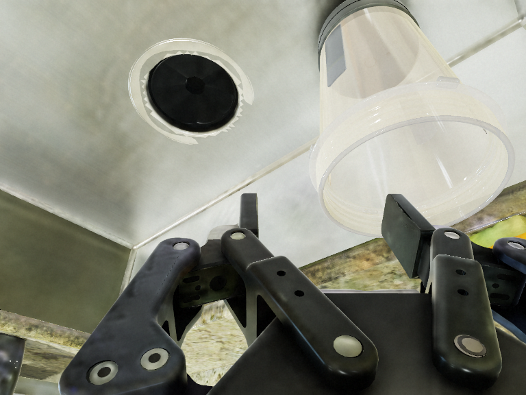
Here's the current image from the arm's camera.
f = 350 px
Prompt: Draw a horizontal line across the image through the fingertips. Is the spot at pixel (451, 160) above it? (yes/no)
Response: yes

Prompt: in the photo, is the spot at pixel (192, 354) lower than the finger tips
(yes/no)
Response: yes

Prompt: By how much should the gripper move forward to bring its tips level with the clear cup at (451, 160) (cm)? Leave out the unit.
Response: 6

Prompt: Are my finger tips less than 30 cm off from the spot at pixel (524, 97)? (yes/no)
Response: yes

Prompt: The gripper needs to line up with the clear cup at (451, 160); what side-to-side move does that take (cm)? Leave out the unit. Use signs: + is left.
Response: -9

